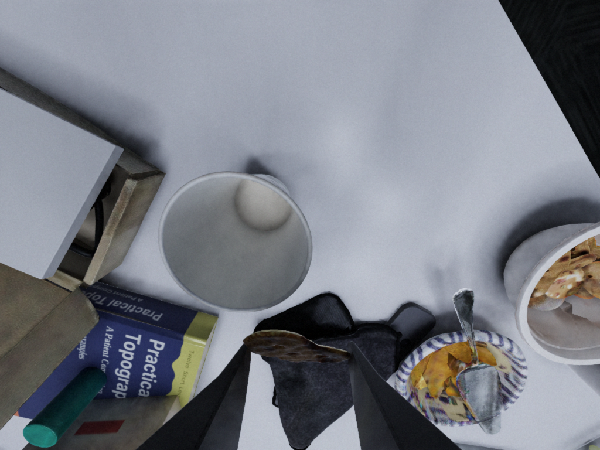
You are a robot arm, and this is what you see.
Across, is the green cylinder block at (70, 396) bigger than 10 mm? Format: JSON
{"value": true}
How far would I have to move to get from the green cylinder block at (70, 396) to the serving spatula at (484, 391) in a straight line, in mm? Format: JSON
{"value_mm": 446}
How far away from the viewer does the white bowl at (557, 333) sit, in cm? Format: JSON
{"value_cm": 25.4}
